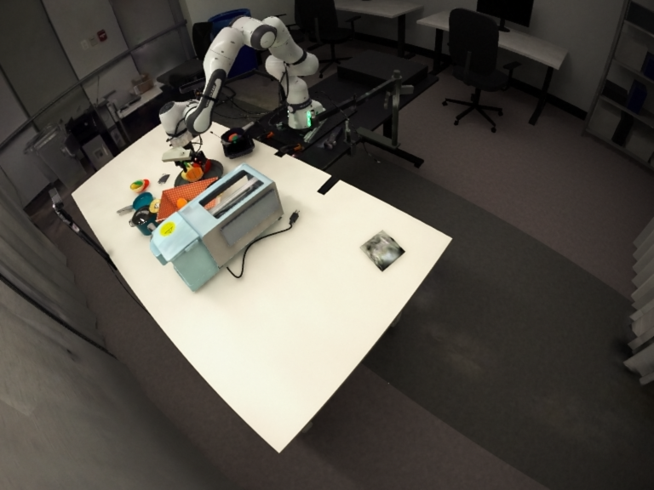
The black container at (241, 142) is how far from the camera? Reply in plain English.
It's about 5.1 feet away.
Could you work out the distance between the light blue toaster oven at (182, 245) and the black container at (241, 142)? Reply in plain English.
Estimated: 2.5 feet.
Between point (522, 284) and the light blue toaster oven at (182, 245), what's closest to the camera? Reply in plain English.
Going with the light blue toaster oven at (182, 245).
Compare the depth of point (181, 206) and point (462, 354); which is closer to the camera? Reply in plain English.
The closer one is point (181, 206).
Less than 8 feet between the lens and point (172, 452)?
yes
